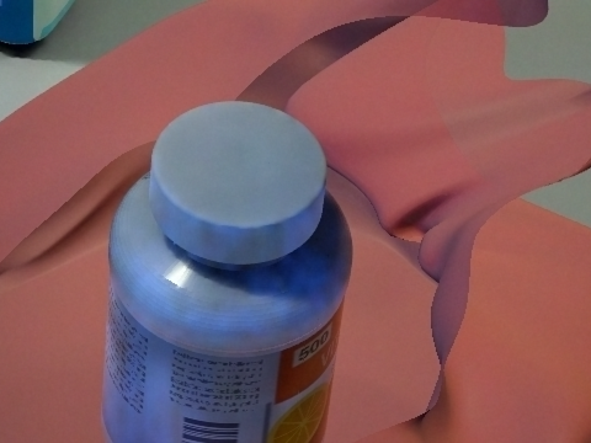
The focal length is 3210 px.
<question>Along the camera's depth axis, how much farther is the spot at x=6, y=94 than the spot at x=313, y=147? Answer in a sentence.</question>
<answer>The depth gap between the spot at x=313, y=147 and the farther spot at x=6, y=94 is 14.2 centimetres.</answer>
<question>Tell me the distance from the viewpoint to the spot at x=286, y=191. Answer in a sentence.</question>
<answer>Looking through the camera, the spot at x=286, y=191 is about 71.2 centimetres away.</answer>
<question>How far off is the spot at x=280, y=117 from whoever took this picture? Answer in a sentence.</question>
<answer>From the viewpoint of this photo, the spot at x=280, y=117 is 72.7 centimetres away.</answer>
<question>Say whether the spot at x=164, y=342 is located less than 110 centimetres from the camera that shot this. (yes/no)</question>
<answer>Yes.</answer>
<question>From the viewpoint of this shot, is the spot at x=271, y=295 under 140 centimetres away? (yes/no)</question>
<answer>Yes.</answer>
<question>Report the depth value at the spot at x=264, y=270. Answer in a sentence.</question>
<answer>The camera is separated from the spot at x=264, y=270 by 72.0 centimetres.</answer>
